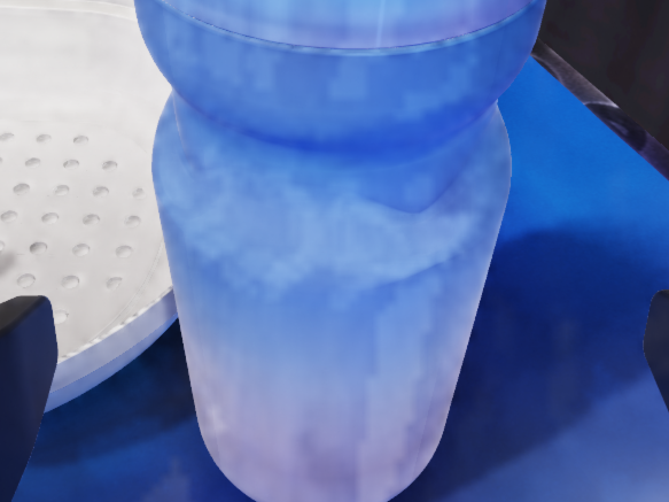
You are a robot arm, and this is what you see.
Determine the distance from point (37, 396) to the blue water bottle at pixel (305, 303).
The 3D distance between point (37, 396) and the blue water bottle at pixel (305, 303) comes to 0.053 m.
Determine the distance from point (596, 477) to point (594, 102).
The 3D distance between point (596, 477) and point (594, 102) comes to 0.201 m.
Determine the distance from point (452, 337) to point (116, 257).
The 3D distance between point (452, 337) and point (116, 257) comes to 0.163 m.
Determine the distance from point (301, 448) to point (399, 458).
The 3D distance between point (301, 448) and point (399, 458) comes to 0.029 m.
